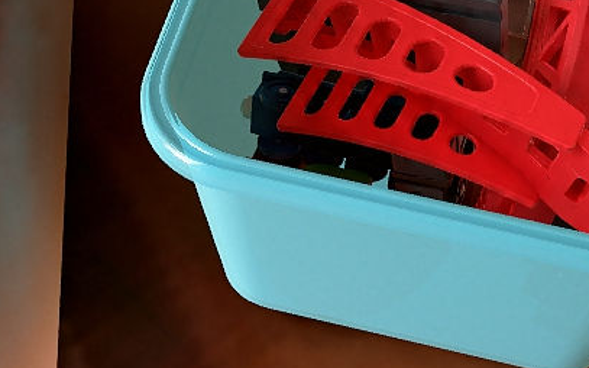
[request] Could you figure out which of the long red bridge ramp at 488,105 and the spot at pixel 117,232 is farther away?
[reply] The spot at pixel 117,232
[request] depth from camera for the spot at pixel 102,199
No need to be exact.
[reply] ~64 cm
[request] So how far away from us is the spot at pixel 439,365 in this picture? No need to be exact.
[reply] ~59 cm
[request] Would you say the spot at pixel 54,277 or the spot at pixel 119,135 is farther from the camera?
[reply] The spot at pixel 119,135
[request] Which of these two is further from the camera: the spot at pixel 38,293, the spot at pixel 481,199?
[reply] The spot at pixel 481,199
